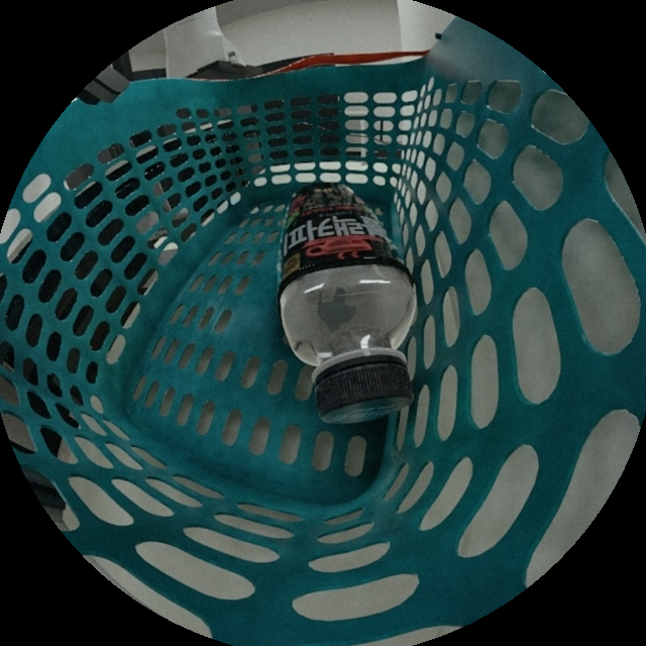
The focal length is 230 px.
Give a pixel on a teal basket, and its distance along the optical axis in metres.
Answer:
(542,425), 0.023 metres

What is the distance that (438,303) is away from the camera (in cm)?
8.4

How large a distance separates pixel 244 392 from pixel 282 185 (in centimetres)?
27.0

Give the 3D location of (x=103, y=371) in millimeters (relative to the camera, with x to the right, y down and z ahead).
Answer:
(-158, 35, 110)

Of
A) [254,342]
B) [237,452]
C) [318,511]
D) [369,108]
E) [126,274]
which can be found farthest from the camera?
[126,274]

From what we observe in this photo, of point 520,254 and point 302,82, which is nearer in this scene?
point 520,254

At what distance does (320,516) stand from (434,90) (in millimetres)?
252

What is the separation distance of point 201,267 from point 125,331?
4.00 inches

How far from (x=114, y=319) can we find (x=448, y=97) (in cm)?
33.2

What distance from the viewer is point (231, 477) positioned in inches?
3.81

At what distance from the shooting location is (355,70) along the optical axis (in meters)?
0.142

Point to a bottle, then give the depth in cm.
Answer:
(340, 237), 10.1 cm

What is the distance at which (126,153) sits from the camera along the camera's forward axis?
99 millimetres

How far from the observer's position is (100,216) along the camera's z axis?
0.421ft

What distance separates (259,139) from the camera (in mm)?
224

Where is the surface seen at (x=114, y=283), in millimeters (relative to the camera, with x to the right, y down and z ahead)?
(-154, -29, 120)

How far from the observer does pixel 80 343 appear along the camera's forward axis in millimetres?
93

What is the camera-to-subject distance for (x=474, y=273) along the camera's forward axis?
12.9cm

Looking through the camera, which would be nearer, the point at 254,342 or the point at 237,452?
the point at 237,452
